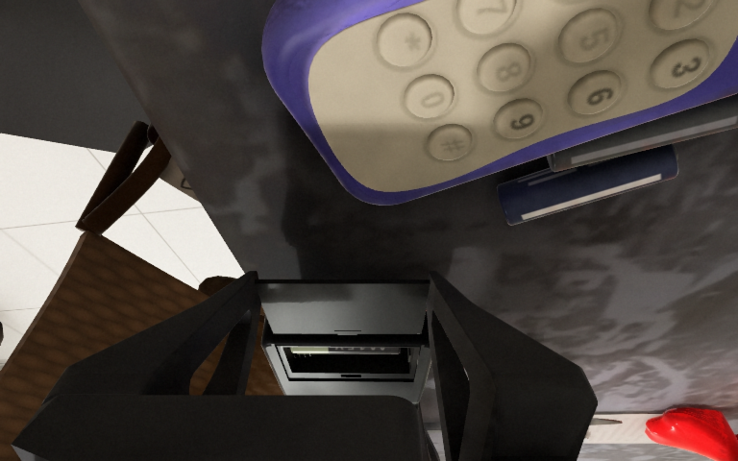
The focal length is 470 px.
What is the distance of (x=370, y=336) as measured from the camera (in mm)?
198

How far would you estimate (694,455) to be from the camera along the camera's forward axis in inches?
17.88

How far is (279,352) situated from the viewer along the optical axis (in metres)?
0.208

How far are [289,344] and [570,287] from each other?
0.410 feet

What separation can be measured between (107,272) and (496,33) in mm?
539

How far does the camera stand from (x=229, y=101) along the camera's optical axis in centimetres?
13.1

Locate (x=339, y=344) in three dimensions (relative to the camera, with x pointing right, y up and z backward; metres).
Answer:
(-0.012, -0.048, -0.197)

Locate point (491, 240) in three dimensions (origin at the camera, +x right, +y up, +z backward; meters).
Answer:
(0.047, -0.004, -0.181)

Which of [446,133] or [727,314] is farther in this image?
[727,314]

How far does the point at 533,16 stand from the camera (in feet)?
0.292

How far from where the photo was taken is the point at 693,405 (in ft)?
1.104

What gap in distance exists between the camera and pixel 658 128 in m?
0.121

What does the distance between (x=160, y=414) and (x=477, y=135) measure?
88 mm

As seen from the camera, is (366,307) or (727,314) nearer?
(366,307)

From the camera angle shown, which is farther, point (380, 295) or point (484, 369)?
point (380, 295)

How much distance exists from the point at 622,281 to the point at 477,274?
65 mm

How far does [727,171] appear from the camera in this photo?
15.2 centimetres

